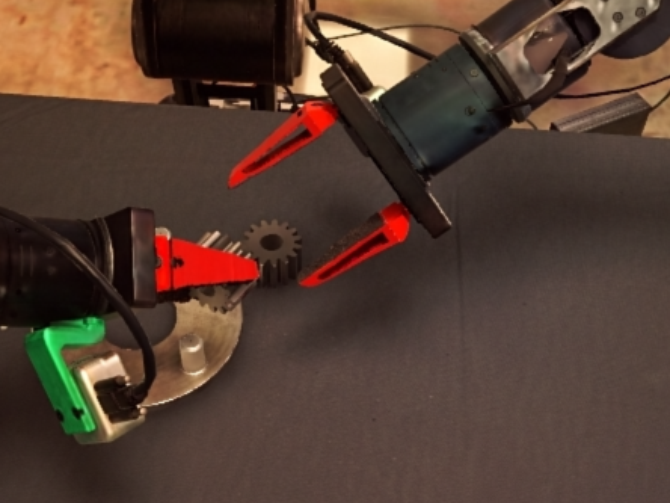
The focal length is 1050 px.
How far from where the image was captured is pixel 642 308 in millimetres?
730

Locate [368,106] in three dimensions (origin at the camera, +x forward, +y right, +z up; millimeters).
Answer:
(585, 19, 81)

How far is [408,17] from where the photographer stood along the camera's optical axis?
2.386m

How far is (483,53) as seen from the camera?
0.572 metres

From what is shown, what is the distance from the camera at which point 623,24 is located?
1.833 feet

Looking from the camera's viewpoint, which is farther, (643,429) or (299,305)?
(299,305)

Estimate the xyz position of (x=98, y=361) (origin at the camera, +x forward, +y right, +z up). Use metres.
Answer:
(0.539, -0.120, -0.056)

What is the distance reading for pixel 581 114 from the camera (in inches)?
80.82

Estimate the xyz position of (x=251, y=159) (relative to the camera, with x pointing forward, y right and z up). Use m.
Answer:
(0.602, -0.048, 0.053)

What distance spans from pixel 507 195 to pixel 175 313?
0.266 meters

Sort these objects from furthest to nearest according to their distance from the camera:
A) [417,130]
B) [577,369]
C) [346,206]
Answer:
[346,206]
[577,369]
[417,130]

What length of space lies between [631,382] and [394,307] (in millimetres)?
166

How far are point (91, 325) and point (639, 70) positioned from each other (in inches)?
77.54

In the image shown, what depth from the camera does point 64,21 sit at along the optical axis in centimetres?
232.9

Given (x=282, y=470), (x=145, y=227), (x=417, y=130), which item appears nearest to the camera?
(x=145, y=227)

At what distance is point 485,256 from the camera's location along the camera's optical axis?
0.756m

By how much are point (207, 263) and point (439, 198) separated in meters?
0.270

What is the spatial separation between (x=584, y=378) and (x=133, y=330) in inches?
13.49

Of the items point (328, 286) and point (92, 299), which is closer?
point (92, 299)

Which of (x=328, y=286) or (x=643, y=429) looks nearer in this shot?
(x=643, y=429)

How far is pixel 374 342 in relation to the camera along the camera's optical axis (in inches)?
27.73

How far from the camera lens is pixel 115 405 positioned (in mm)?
524

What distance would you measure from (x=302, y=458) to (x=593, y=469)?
0.180 meters
